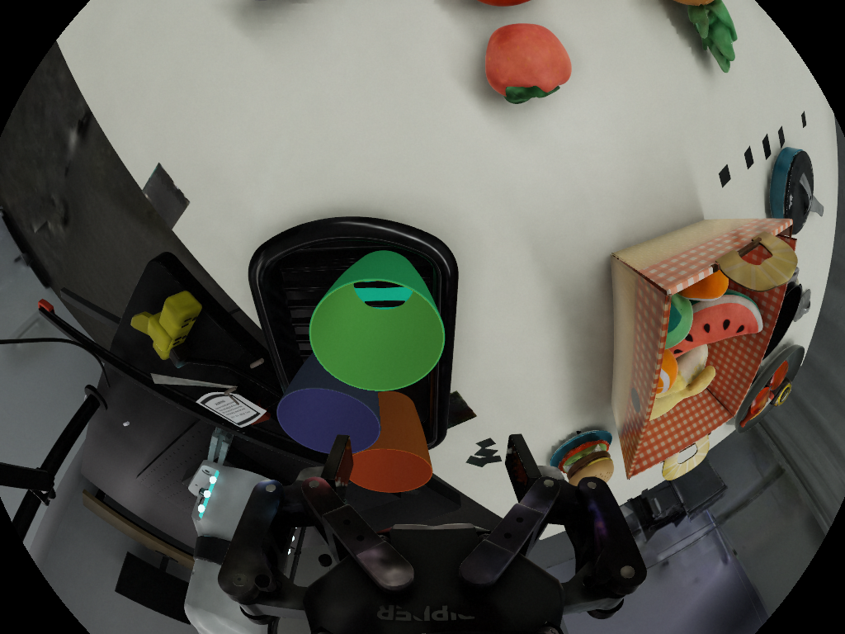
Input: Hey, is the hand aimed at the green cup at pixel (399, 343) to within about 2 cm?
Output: no
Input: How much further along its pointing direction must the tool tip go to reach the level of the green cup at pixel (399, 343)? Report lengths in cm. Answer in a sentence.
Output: Measured along the approach axis, the fingertips are short of the green cup at pixel (399, 343) by 6.1 cm.
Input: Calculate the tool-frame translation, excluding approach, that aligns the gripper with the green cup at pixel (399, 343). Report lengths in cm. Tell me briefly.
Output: The gripper should go 2.0 cm left and 3.9 cm up.
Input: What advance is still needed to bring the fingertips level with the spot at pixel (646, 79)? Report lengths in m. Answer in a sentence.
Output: The gripper's remaining advance to be level with the spot at pixel (646, 79) is 0.041 m.
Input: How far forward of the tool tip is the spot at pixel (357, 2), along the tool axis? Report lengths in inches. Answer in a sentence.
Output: Moving straight along its axis, the tool tip reaches the level of the spot at pixel (357, 2) after 0.9 in.
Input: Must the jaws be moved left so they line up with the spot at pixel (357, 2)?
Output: yes
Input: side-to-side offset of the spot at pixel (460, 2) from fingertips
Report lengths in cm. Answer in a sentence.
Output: The arm's lateral step to align the jaws with the spot at pixel (460, 2) is 2.1 cm right.
